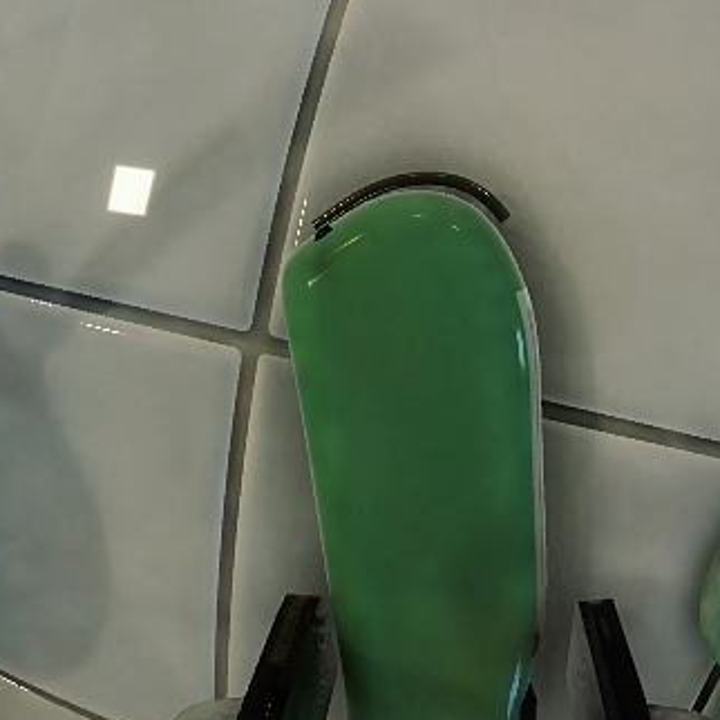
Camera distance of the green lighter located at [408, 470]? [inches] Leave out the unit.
3.4
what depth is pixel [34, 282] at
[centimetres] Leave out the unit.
12.0
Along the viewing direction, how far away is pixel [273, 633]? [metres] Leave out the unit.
0.096
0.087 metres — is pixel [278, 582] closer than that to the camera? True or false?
False.
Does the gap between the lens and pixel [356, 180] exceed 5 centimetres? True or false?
True.
